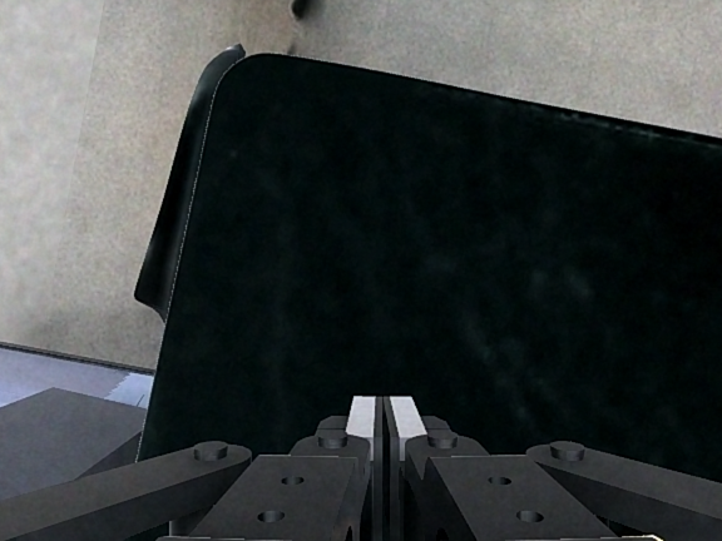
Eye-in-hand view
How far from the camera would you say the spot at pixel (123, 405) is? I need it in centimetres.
68.5
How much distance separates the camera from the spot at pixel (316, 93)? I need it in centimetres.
35.5
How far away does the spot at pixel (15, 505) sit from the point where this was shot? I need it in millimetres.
67
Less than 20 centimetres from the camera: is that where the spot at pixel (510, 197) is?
no
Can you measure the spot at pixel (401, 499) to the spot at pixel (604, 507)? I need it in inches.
1.3
